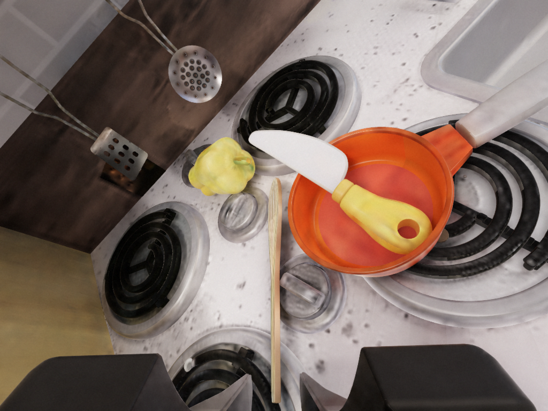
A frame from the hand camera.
Query: Nearer to camera: the wooden utensil near (x=274, y=355), or the spot at pixel (x=383, y=30)? Format: JSON
Result: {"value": "wooden utensil near (x=274, y=355)"}
Query: What distance is the yellow bell pepper near (x=219, y=160) from the camera at? Give it in millimetres. Format: JSON
Result: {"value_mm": 239}
Query: quick q: the toy utensil near (x=301, y=157) under 110 millimetres from the cam? Format: JSON
Result: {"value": false}
Query: Compute the norm of the vector from the yellow bell pepper near (x=219, y=160) to the wooden utensil near (x=274, y=355). Give it in millimetres. Format: JSON
Result: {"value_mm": 148}
Query: What is the direct line distance between the turner near (x=108, y=133) and the stove knob near (x=298, y=296)? Give it in millimetres. Format: JSON
Result: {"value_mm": 210}
